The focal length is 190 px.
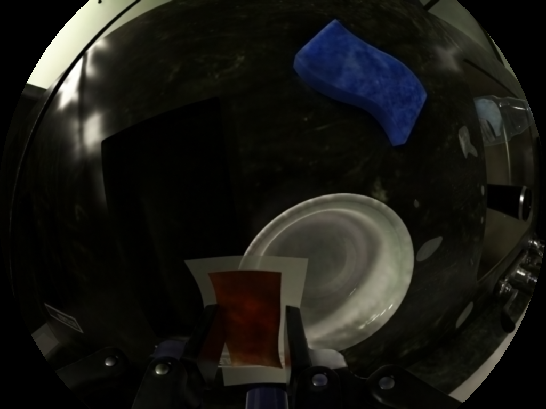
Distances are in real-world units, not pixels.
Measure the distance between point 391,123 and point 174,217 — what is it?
0.420 metres

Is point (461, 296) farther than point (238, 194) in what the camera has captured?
Yes

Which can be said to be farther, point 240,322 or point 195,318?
point 195,318

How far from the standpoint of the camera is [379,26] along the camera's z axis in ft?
0.395

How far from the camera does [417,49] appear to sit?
0.123 m

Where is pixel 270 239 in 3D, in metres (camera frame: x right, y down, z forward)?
(-0.001, 0.019, 0.100)

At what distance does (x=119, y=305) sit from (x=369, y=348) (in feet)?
1.031

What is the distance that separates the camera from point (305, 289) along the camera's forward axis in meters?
0.146

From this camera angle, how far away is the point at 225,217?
79.3cm

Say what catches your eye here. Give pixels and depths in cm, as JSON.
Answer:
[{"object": "sauce packet", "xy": [241, 289], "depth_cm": 7.4}, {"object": "blue sponge", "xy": [345, 59], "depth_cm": 11.0}]

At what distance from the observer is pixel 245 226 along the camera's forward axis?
0.144 m

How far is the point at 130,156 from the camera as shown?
251mm

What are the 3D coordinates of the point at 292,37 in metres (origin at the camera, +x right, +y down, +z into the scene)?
(0.018, -0.152, 0.124)

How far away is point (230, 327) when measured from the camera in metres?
0.077

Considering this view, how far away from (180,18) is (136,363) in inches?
10.75

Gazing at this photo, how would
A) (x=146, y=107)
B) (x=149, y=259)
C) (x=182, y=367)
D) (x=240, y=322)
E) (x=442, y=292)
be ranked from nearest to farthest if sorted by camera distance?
(x=182, y=367) → (x=240, y=322) → (x=146, y=107) → (x=442, y=292) → (x=149, y=259)

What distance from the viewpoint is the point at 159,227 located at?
1.044ft

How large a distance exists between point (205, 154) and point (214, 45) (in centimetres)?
54.9
